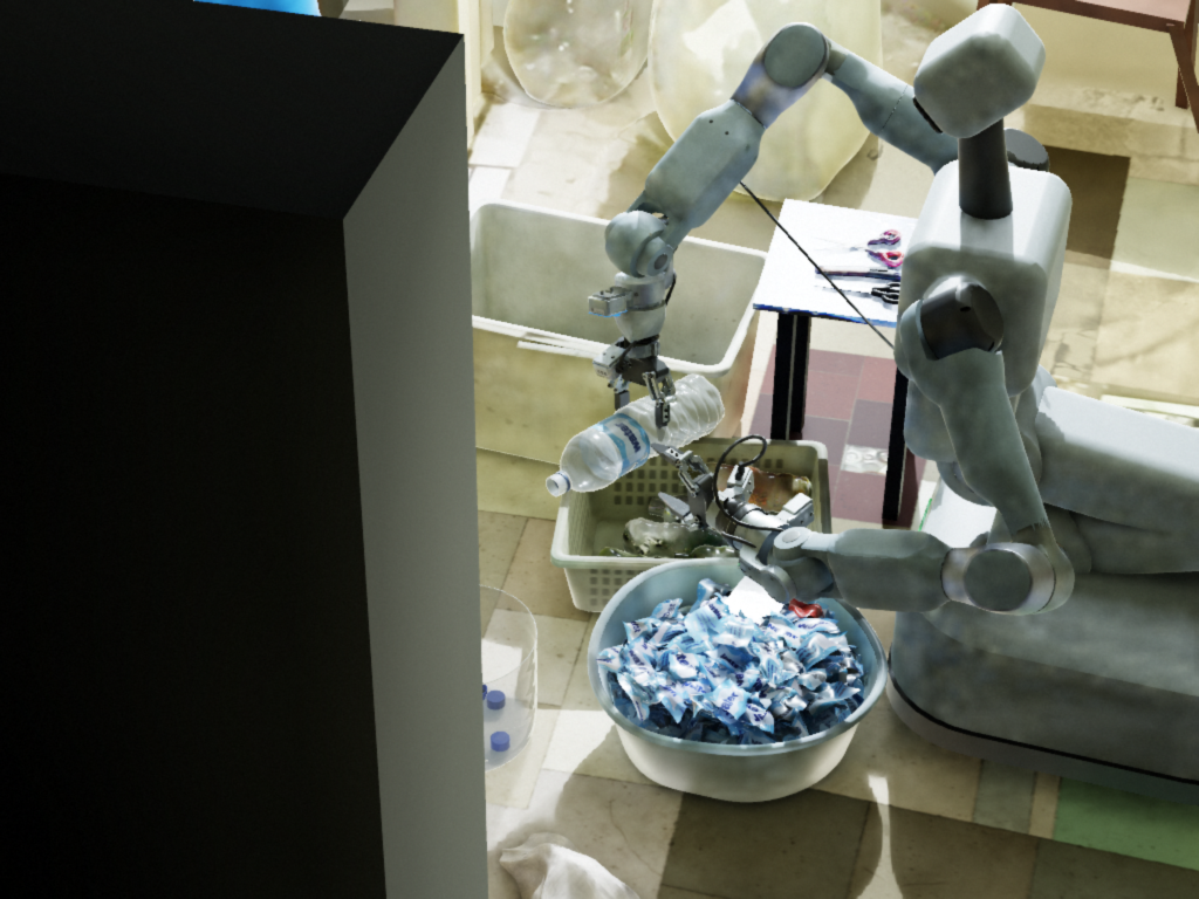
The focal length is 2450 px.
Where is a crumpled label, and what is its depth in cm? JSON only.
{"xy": [692, 664], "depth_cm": 354.4}
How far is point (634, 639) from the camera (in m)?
3.639
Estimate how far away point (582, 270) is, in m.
4.326
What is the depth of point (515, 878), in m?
3.431
